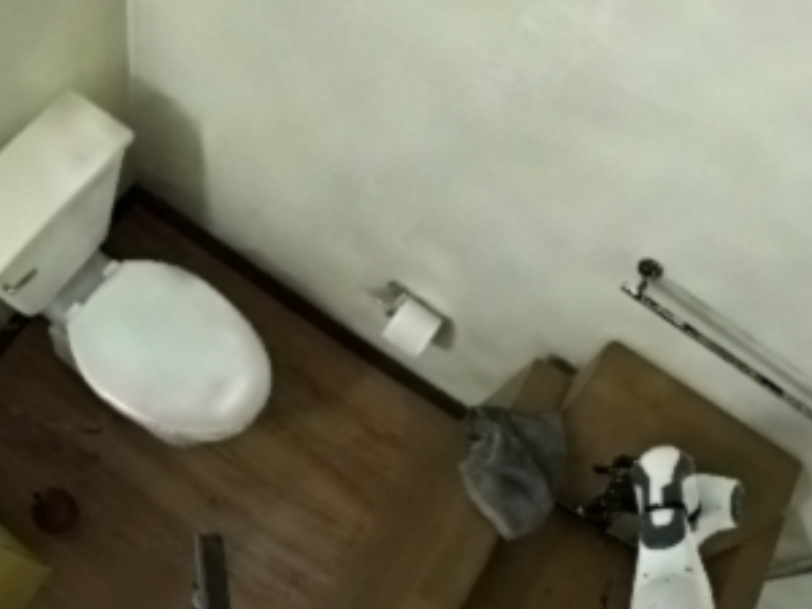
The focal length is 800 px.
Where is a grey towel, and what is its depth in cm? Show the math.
Pixel: (493, 480)
Edges: (505, 538), (517, 411)
Size in pixels = sqrt((517 - 505)^2 + (538 - 411)^2) = 128 px
Physical size ≈ 26.9 cm
Distance from the camera = focal length * physical size / size in pixels = 800 * 26.9 / 128 = 168.1 cm
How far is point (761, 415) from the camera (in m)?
1.600
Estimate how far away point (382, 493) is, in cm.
223.5
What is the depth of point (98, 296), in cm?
181.9
